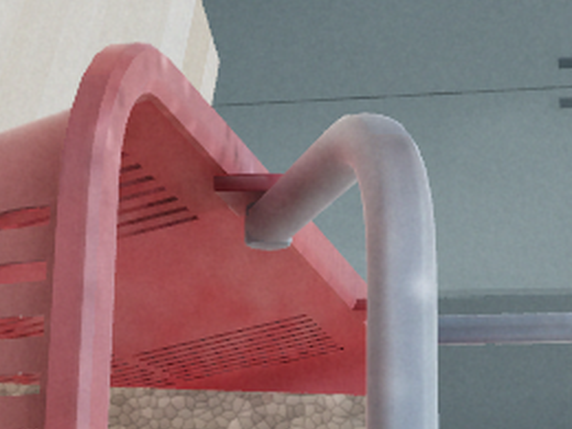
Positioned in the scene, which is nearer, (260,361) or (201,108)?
(201,108)

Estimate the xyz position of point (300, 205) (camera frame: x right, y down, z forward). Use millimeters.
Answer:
(2, -1, 216)

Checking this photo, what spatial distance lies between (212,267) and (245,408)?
0.053m

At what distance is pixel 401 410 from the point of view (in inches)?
6.53

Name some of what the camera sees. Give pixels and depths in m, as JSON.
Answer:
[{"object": "red basket", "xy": [240, 280], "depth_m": 0.314}]

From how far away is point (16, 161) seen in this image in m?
0.188

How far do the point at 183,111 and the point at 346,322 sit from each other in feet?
0.585

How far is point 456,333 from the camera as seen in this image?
1.192ft

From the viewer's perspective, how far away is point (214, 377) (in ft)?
1.381

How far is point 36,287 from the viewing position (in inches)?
7.11

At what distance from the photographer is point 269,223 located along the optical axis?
0.754 feet

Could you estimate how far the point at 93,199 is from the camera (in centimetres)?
17.1

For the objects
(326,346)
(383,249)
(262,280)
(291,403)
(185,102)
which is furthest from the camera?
(326,346)

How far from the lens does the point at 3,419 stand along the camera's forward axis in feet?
0.585

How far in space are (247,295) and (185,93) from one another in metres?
0.124

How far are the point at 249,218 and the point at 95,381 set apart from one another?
7.6 centimetres

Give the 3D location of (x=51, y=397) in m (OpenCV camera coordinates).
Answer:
(-0.027, 0.021, 0.166)

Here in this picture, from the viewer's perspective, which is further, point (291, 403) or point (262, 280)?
point (262, 280)
